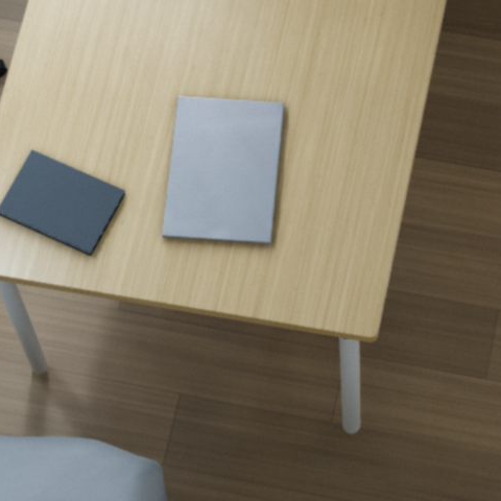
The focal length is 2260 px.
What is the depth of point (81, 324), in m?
5.161
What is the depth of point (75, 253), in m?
4.426
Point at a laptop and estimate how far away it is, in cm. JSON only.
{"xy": [207, 201], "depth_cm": 444.0}
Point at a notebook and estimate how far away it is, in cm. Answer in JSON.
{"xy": [40, 204], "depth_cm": 445.2}
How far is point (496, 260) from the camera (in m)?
5.182
